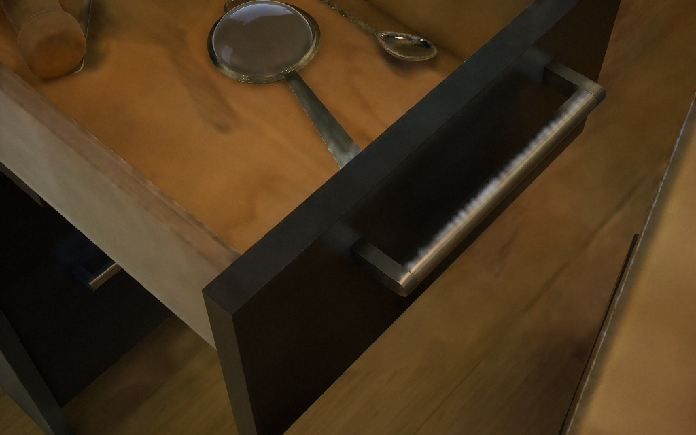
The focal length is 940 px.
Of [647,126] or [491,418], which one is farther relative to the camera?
[647,126]

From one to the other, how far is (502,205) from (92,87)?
0.909 ft

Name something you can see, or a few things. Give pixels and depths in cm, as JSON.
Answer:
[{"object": "long utensil", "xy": [391, 41], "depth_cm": 63.8}, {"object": "small strainer", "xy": [255, 49], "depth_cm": 60.8}, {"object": "wooden utensil", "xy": [38, 21], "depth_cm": 60.1}]

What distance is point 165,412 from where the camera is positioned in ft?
3.74

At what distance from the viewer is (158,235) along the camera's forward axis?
46.5 cm

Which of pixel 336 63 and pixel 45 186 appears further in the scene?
pixel 336 63

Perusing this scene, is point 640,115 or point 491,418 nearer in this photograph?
point 491,418

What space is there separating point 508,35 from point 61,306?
0.60 meters

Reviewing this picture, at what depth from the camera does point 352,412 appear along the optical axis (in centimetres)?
113.8

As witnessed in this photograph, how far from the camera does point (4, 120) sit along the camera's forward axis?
1.751 feet

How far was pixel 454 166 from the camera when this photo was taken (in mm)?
494

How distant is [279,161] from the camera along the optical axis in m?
0.58

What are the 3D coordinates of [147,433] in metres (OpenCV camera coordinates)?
(-0.240, 0.258, 1.124)

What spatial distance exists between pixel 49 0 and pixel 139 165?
0.14m

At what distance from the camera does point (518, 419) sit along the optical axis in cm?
113.0

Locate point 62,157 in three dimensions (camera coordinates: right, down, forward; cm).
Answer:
(-15.1, -3.2, 49.7)

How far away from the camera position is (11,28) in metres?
0.65

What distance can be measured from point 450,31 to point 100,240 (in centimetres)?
26.2
